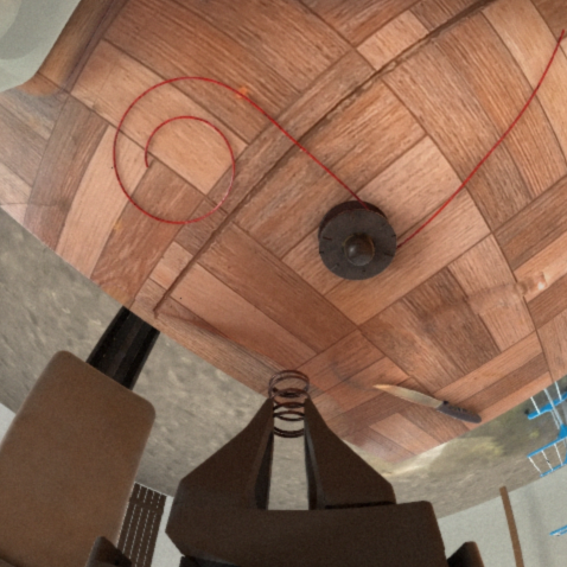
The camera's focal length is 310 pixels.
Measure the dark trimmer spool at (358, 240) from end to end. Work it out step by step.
True size ≈ 5.6 cm
Endpoints: (318, 240), (397, 240)
Size in pixels = 397 − 318 = 79 px
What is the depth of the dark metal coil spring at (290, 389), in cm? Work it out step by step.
True size ≈ 2.2 cm
Endpoints: (268, 391), (309, 388)
Size in pixels = √((309 − 268)² + (391 − 388)²) = 41 px
Depth = focal length × true size / size in pixels = 310 × 2.2 / 41 = 16.6 cm
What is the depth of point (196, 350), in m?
0.32
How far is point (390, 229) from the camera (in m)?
0.20
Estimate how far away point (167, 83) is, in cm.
15.8
